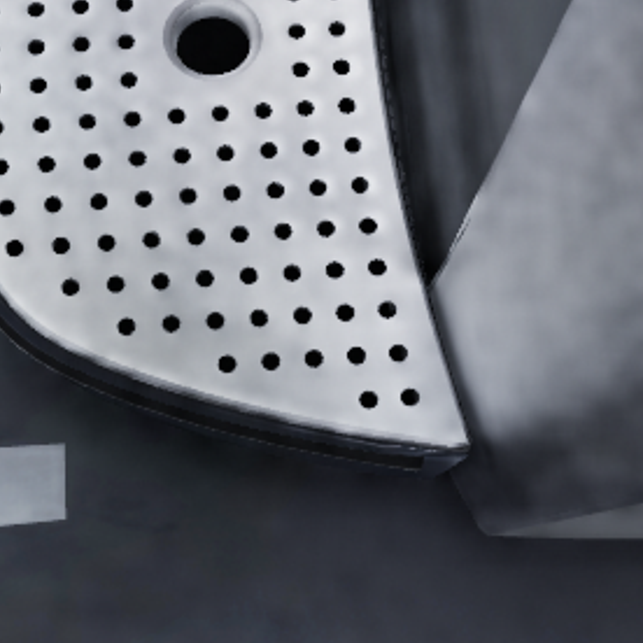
<question>How long would a straight line from pixel 227,208 to the perforated tray at 189,373 be?</question>
<answer>36mm</answer>
<question>Of pixel 299,33 and the perforated tray at 189,373, which is a longer way from the camera?</question>
<answer>Pixel 299,33</answer>
<question>If you measured straight from pixel 506,341 to pixel 492,450 with a ruler, what would you get?</question>
<answer>30mm</answer>
<question>what is distance of pixel 227,208 to the camera</question>
<answer>164mm</answer>
<question>Find the depth of pixel 492,450.</question>
<answer>149mm</answer>
<question>At what distance from the camera does pixel 331,43 appear?</question>
<answer>181mm</answer>
<question>Seen from the camera, which is farther off, pixel 506,341 or pixel 22,157?</question>
<answer>Pixel 22,157</answer>
<question>Distance of pixel 387,441 from the lens?</question>
<answer>152mm</answer>
